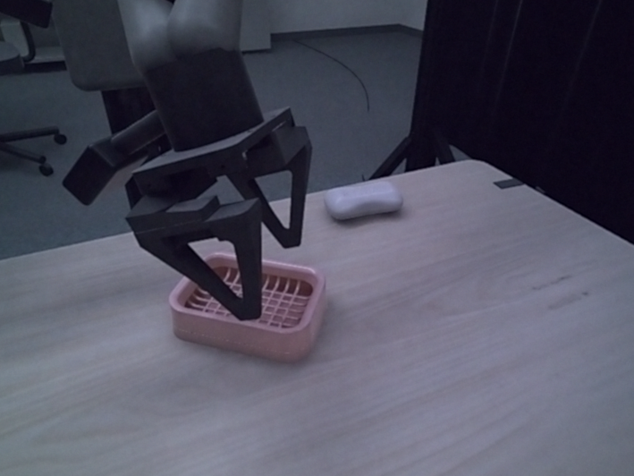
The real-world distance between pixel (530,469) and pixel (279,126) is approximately 26.8 centimetres.
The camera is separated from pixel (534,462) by 29.3 centimetres.
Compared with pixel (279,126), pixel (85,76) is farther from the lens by 36.4 centimetres.
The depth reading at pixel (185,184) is 25.4 centimetres.
